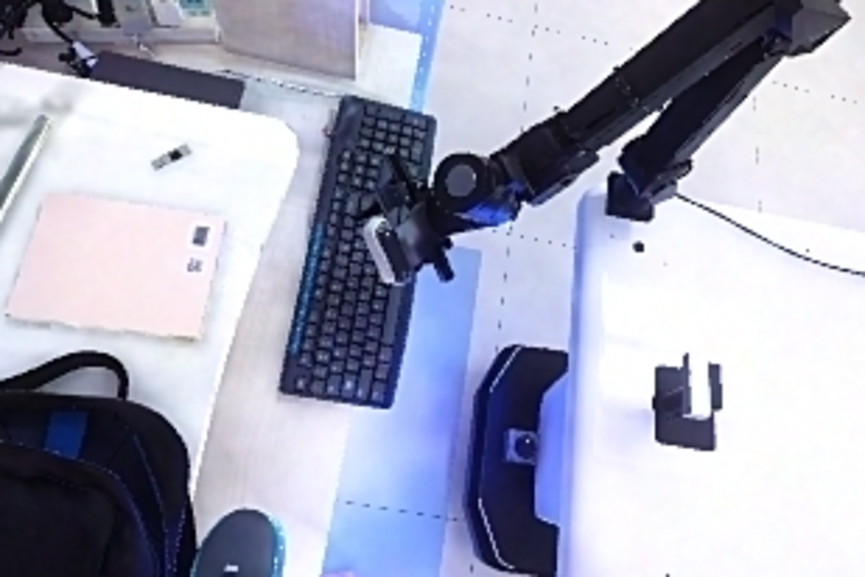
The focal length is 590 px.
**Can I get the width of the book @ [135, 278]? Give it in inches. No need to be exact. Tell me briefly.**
About 9 in, judging by the image.

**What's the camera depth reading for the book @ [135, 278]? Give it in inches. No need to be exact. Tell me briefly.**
Depth: 28 in.

